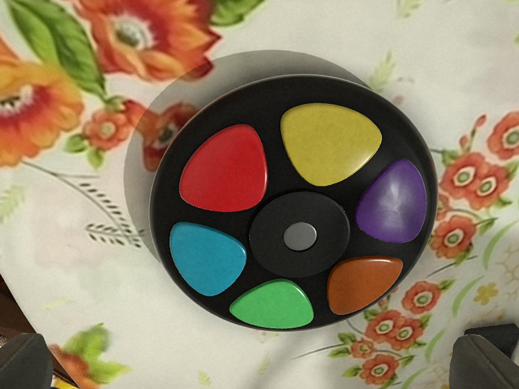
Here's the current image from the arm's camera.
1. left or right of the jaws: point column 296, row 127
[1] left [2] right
2
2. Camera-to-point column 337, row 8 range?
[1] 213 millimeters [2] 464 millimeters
1
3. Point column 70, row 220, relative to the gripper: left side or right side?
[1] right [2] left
2
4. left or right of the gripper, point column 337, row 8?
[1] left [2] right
2
